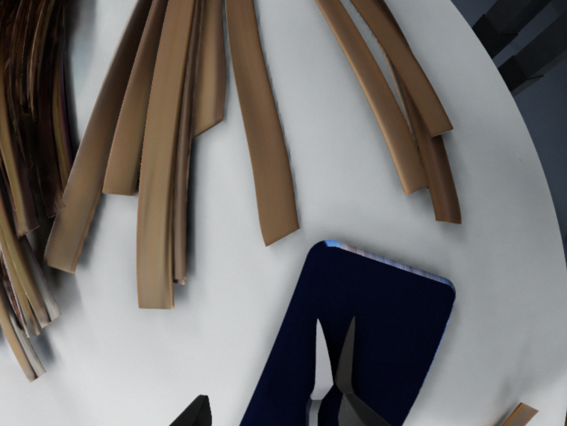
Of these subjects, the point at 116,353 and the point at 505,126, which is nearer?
the point at 116,353

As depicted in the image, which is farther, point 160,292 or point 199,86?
point 199,86

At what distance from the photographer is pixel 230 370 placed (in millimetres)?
124

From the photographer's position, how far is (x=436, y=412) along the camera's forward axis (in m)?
0.127

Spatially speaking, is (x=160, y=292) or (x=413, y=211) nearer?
(x=160, y=292)

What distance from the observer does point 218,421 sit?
0.119 meters

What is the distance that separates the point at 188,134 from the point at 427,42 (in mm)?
165

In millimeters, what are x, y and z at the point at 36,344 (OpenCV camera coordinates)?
(-143, 79, 115)

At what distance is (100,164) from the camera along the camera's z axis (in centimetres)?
12.5

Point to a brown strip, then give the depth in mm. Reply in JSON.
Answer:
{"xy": [274, 193], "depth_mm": 132}

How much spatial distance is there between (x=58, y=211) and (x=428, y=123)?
0.192 m

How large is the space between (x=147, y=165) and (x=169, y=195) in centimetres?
1.8

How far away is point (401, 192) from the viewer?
14.1 cm

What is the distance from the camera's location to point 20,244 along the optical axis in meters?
0.102

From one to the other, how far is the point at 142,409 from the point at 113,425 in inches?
1.02

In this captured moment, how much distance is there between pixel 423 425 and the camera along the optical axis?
0.125 m

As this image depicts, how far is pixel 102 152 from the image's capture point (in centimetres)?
12.6

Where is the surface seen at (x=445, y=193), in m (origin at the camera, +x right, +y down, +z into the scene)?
(0.084, -0.009, 0.134)
